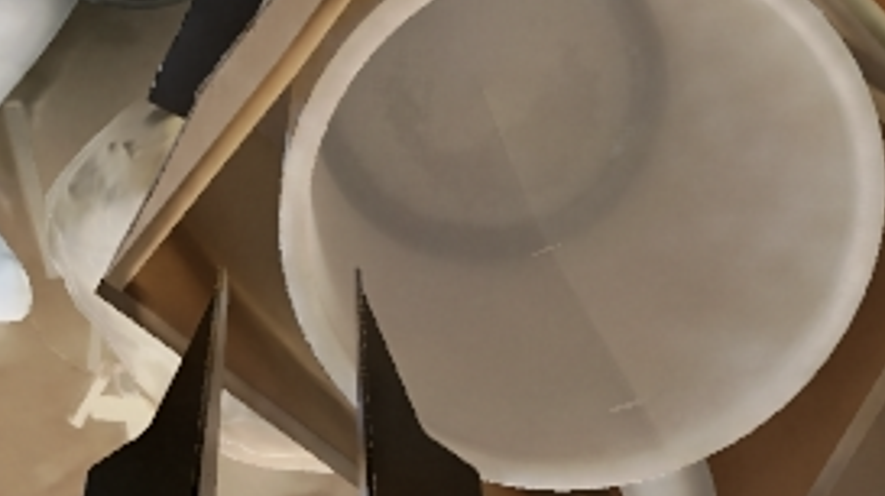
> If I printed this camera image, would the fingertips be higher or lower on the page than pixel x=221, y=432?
higher
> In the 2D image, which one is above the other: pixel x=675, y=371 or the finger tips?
the finger tips
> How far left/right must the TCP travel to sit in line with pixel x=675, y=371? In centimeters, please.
6.2 cm right
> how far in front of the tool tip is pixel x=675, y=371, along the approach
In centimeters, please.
0.9 cm
